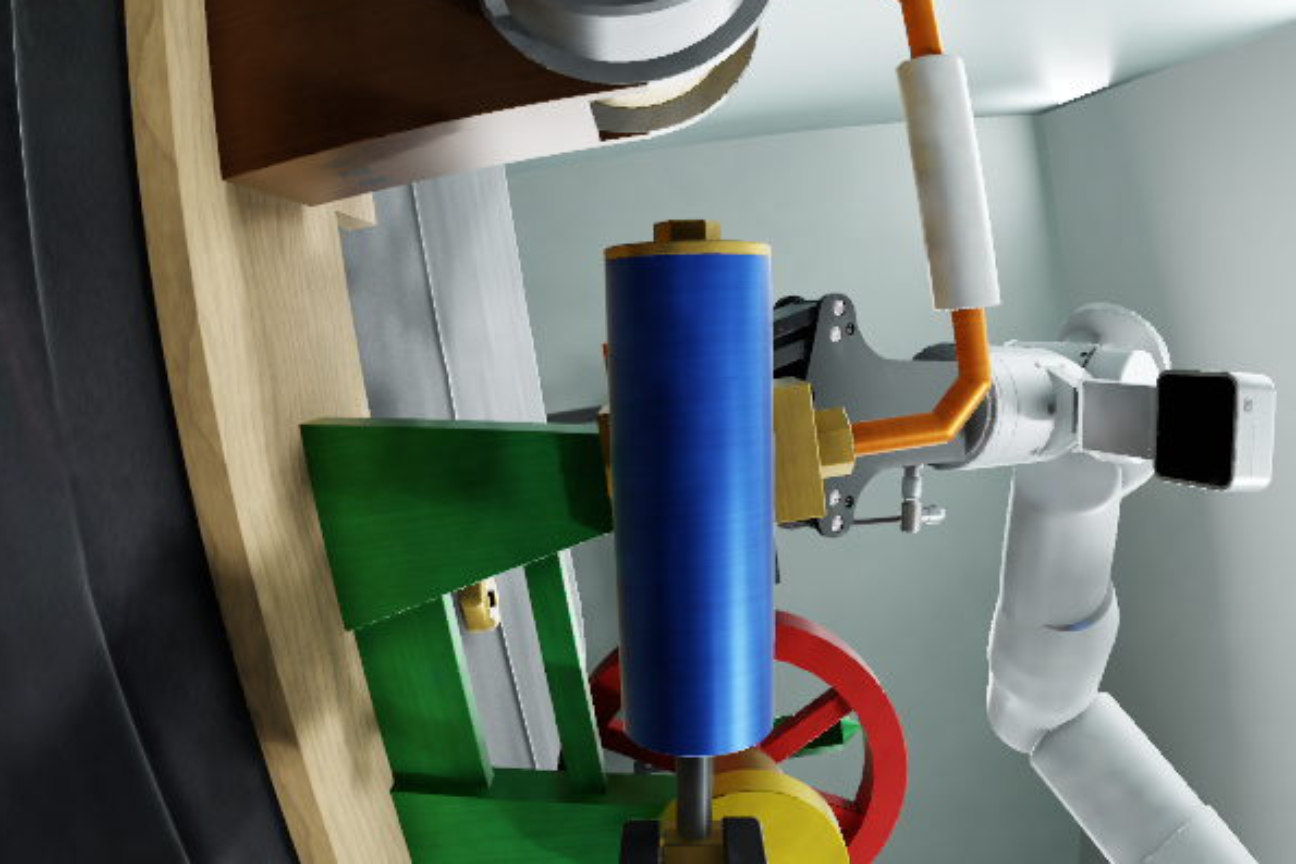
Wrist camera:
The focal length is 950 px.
The span of the cylinder at [713, 532] from edge to edge is 27 mm.
Lengthwise, the cylinder at [713, 532] comes in at around 90 mm.
In this photo, of the pipe at [924, 99] and the cylinder at [713, 532], the one closer to the camera is the cylinder.
Measured in 3D, the distance from the pipe at [924, 99] to the cylinder at [713, 532] is 119 mm.
